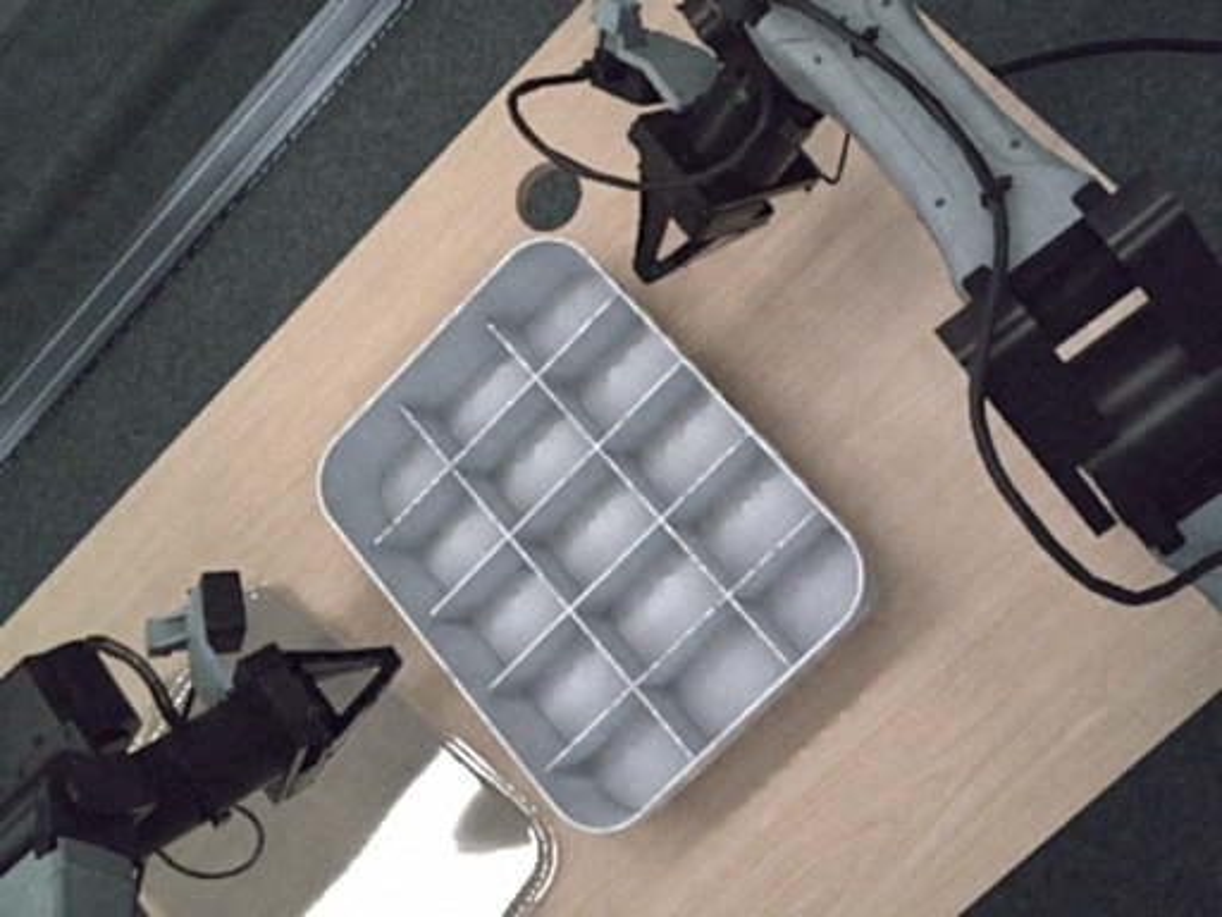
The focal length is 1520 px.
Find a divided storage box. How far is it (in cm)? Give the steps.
Position in the image: (597, 552)
Edges: (410, 357), (752, 723)
Size in pixels = √((752 - 410)² + (723 - 357)²) = 501 px
Physical size ≈ 31.4 cm
Distance from the camera = focal length × physical size / size in pixels = 1520 × 31.4 / 501 = 95.3 cm
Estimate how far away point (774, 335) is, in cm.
95.7
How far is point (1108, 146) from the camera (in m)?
1.49
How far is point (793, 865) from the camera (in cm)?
91.3
